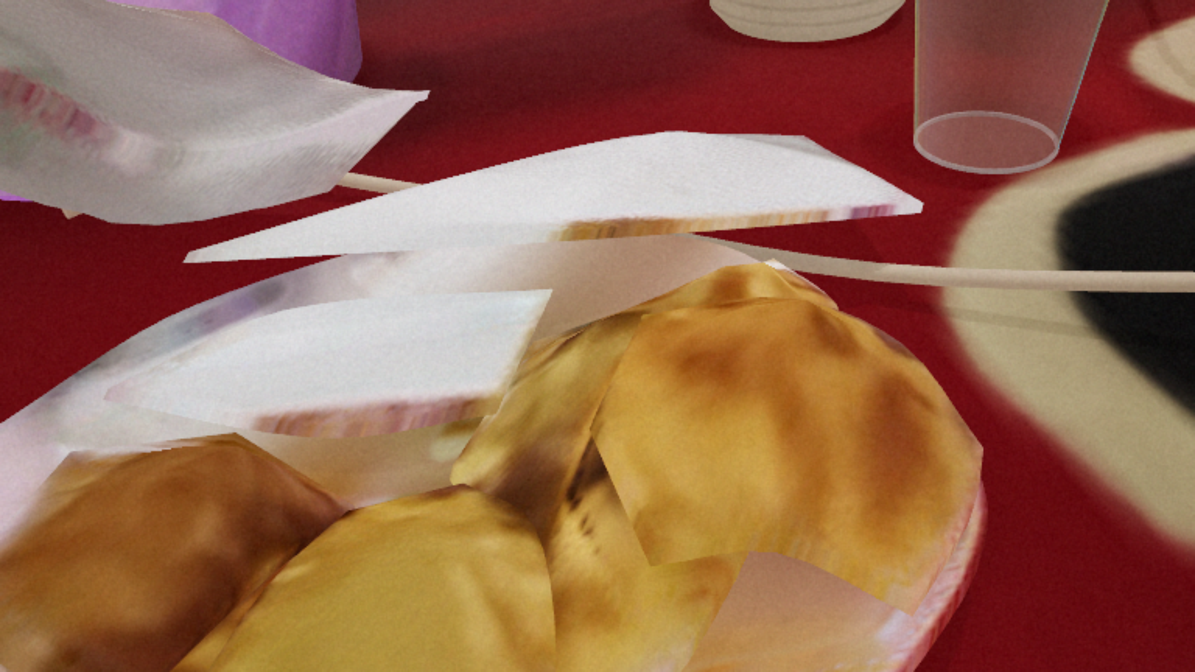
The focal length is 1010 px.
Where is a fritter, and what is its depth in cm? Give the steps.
Position in the image: (823, 490)
Edge pixels: (597, 407), (980, 481)
Apparent size = √((980 - 597)² + (481 - 407)²) = 390 px
Physical size ≈ 7.7 cm
Depth = focal length × physical size / apparent size = 1010 × 7.7 / 390 = 19.9 cm
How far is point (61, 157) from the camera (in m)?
0.23
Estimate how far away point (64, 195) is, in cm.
23.9
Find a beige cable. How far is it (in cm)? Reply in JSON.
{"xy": [817, 265], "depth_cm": 29.8}
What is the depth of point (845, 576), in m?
0.18
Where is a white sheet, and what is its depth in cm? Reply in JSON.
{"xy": [529, 187], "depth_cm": 29.3}
